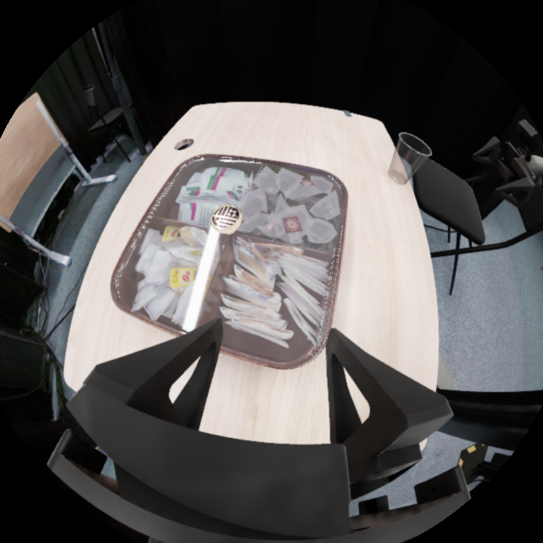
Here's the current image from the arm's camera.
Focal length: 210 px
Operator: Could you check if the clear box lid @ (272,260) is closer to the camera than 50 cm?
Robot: yep
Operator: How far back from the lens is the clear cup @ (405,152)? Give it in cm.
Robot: Its depth is about 27.4 cm.
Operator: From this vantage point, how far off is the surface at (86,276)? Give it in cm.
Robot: I'd say 27.1 cm.
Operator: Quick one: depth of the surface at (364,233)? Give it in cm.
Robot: About 29.7 cm from the camera.
